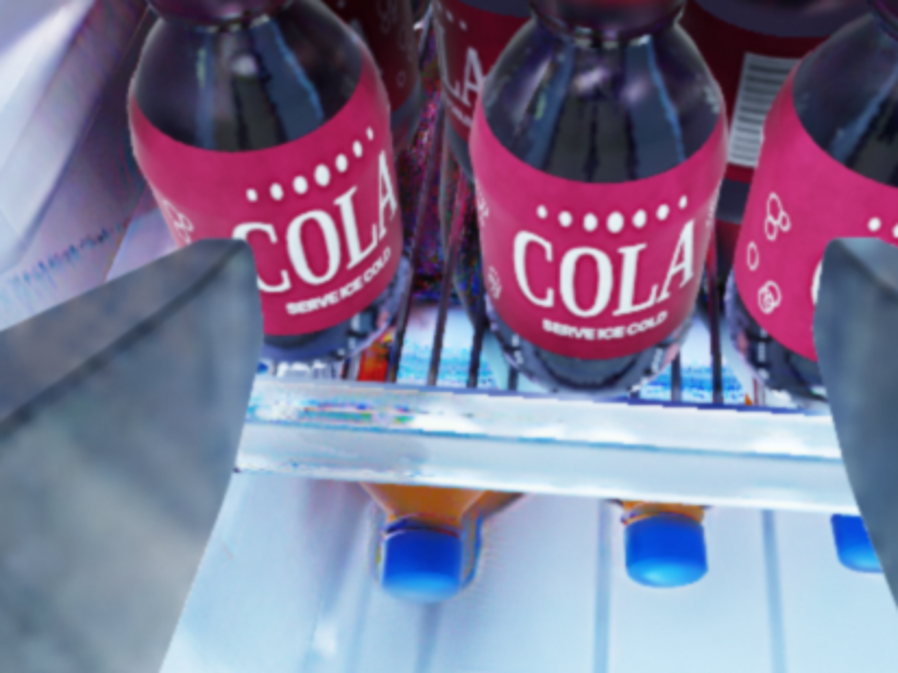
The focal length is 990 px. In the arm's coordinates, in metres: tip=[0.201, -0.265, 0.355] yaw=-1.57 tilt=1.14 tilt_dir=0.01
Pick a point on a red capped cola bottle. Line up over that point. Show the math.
Red capped cola bottle: pixel (607, 292)
Spot straight below the gripper: below the image
Gap right in the image: about 0.014 m
Gap up in the image: about 0.062 m
Image right, in the arm's axes = (cos(yaw), sin(yaw)) = (cos(-1.57), sin(-1.57)) = (0.001, -1.000)
Image up, in the arm's axes = (-sin(yaw), cos(yaw)) = (1.000, 0.001)
Move = gap right * image right + gap up * image up = 0.014 * (0.001, -1.000) + 0.062 * (1.000, 0.001) = (0.062, -0.014) m
New position = tip + move = (0.201, -0.265) + (0.062, -0.014) = (0.263, -0.279) m
Length of the move = sqrt(0.062^2 + (-0.014)^2) = 0.064 m
Lined up before the move (within 0.02 m)? 0.064 >= 0.02, so no
